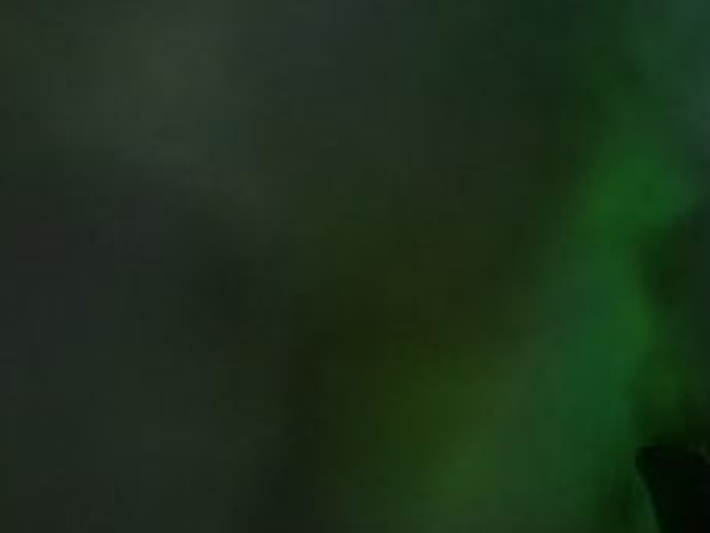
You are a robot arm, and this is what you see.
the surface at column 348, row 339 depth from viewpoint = 15.6 cm
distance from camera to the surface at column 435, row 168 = 15.2 cm
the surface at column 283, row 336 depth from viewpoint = 15.3 cm
